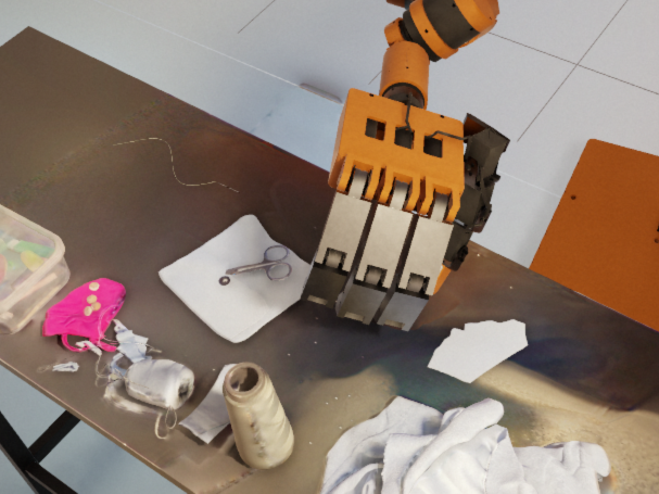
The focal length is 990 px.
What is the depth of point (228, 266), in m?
1.081
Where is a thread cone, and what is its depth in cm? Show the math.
Pixel: (254, 403)
Edges: (231, 424), (282, 407)
Size in the image = √((282 − 231)² + (424 − 407)²) = 54 px
Actual size ≈ 4.7 cm
Distance = focal length × actual size / size in the image = 990 × 4.7 / 54 = 86.2 cm
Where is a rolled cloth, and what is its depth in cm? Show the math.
Pixel: (152, 375)
Edges: (142, 401), (157, 359)
Size in the image = √((157 − 142)² + (401 − 359)²) = 45 px
Actual size ≈ 4.2 cm
Distance = focal length × actual size / size in the image = 990 × 4.2 / 45 = 92.4 cm
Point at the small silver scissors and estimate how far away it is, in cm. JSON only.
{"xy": [270, 264], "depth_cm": 107.5}
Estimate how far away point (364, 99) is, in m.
0.951
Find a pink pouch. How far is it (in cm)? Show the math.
Pixel: (70, 323)
Edges: (49, 308), (112, 319)
Size in the image = √((112 − 49)² + (319 − 308)²) = 64 px
Actual size ≈ 6.9 cm
Distance = focal length × actual size / size in the image = 990 × 6.9 / 64 = 106.7 cm
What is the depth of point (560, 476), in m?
0.847
